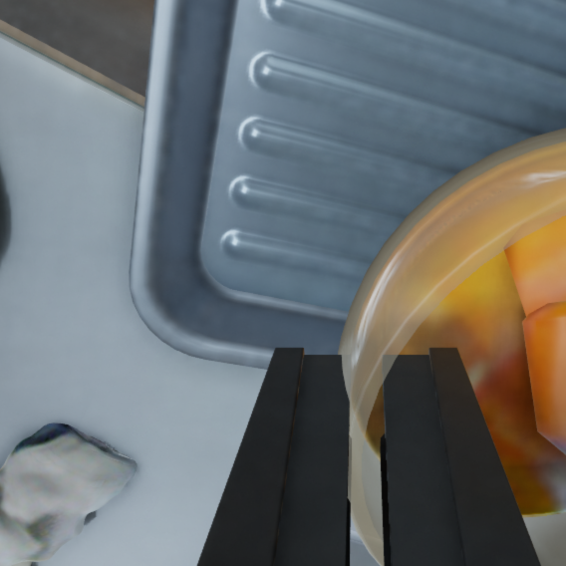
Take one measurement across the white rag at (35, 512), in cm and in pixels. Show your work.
Actual span ≈ 7.0 cm
Edge pixels: (8, 456), (54, 552)
Span in the image = sqrt((54 - 8)^2 + (552 - 456)^2) = 106 px
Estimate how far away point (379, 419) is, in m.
0.121
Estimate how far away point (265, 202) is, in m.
0.311
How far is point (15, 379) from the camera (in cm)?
35.1
